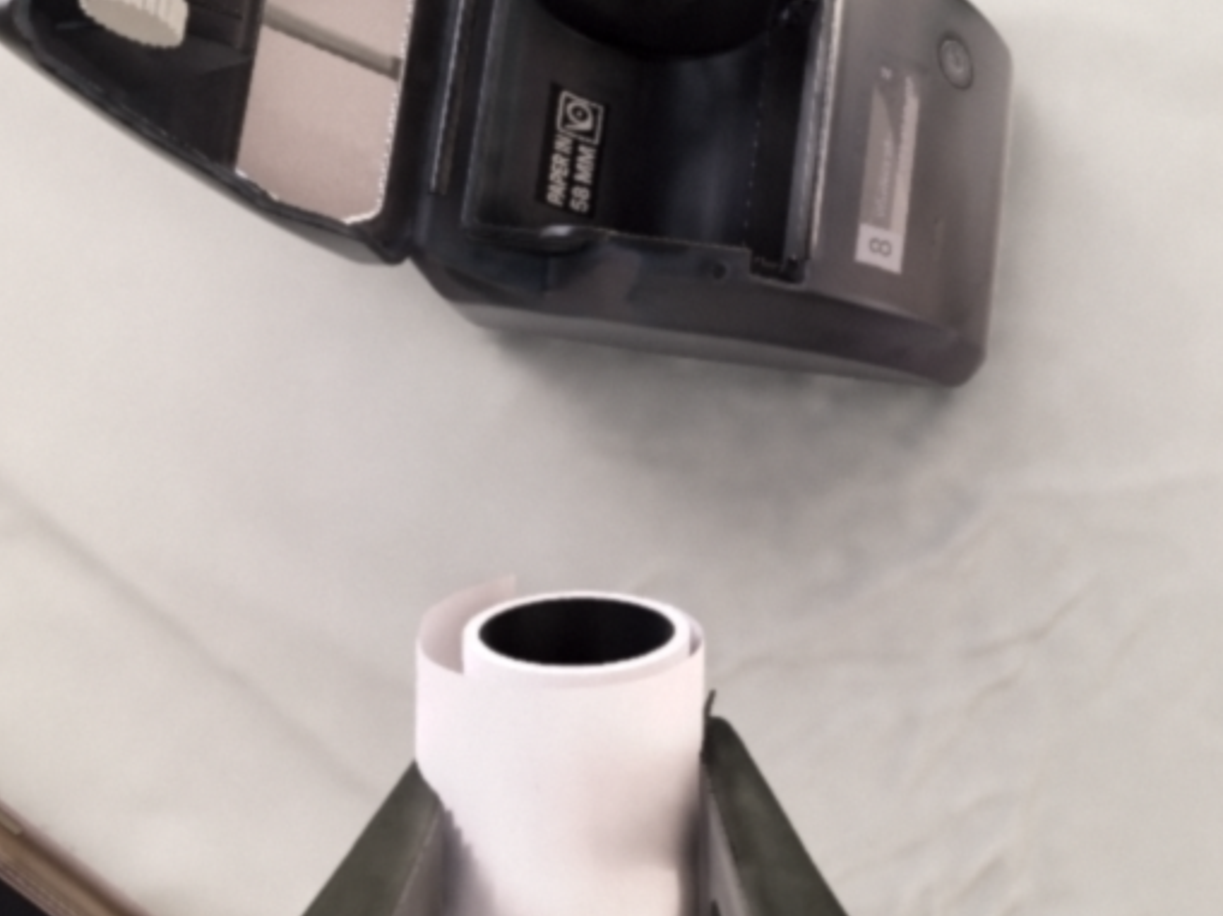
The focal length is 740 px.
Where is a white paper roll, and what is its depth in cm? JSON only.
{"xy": [561, 751], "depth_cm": 7.5}
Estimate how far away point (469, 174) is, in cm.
14.6
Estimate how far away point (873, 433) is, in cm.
18.4
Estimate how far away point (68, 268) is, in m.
0.193
